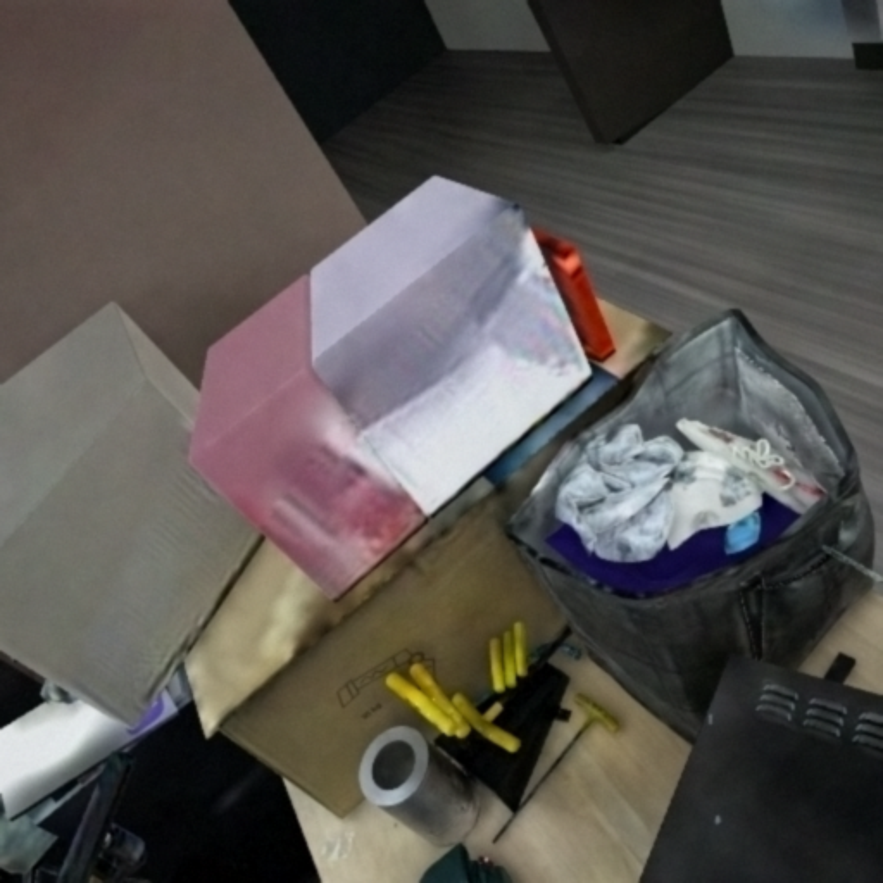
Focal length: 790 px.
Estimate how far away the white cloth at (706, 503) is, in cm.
96.7
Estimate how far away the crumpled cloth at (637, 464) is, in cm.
102.8
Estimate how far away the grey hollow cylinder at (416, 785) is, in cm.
107.5
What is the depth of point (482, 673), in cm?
116.0
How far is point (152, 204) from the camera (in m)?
1.327
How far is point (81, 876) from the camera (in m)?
0.941
